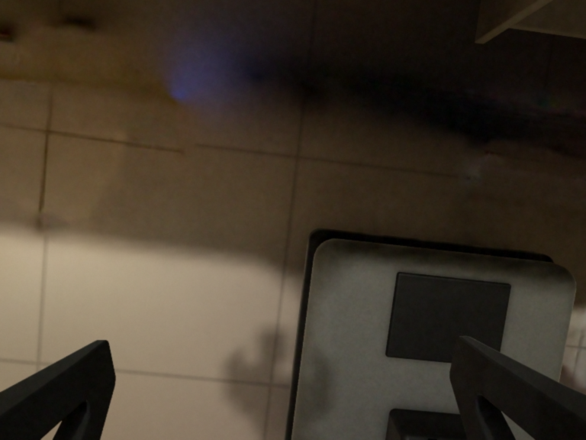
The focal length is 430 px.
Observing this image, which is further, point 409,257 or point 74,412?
point 409,257

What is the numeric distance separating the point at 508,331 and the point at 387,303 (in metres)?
0.219

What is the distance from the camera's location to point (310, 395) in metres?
0.748

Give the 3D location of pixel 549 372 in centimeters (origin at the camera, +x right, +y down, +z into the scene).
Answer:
(45.4, 26.9, 75.7)

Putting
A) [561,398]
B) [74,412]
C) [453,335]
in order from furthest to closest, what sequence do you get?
[453,335]
[74,412]
[561,398]

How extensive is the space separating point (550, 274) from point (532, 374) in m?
0.776

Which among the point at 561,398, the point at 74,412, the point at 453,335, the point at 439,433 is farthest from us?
the point at 453,335

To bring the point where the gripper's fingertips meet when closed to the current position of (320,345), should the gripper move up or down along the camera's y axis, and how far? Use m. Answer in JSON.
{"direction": "down", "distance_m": 0.180}

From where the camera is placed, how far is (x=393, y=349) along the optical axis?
73.3 cm

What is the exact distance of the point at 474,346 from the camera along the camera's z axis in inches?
4.02

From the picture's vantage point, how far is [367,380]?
744 millimetres

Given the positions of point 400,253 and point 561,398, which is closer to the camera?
point 561,398

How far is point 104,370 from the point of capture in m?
0.106

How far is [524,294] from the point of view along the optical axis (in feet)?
2.427

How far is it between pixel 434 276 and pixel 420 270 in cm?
2.6

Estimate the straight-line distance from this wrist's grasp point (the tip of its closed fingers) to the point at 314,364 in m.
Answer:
0.667

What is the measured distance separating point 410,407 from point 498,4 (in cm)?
75.3

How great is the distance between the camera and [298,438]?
76.6 centimetres

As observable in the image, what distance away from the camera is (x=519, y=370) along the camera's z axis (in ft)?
0.287

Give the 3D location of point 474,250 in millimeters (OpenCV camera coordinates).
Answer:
(351, 58, 825)

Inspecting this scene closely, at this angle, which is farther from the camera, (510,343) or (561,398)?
(510,343)

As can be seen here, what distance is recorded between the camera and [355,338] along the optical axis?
73.5 cm

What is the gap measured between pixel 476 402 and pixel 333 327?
0.646 meters

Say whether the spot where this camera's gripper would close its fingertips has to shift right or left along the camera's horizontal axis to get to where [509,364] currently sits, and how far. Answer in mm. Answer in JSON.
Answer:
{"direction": "right", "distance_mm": 48}

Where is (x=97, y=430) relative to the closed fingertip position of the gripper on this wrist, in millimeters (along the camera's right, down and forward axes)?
(-44, 14, -11)

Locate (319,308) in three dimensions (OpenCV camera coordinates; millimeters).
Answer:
(45, 152, 736)
